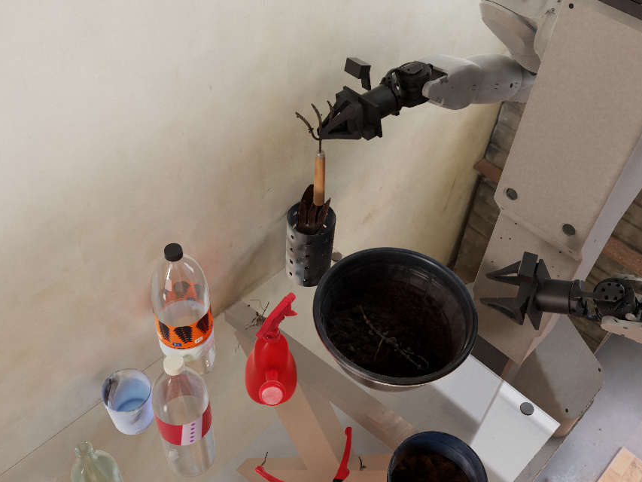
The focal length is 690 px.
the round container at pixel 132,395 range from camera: 1.33 metres
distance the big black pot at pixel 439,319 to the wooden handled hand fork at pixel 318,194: 0.38 metres
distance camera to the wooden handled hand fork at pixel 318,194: 1.30 metres
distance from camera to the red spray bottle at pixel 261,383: 1.30 metres
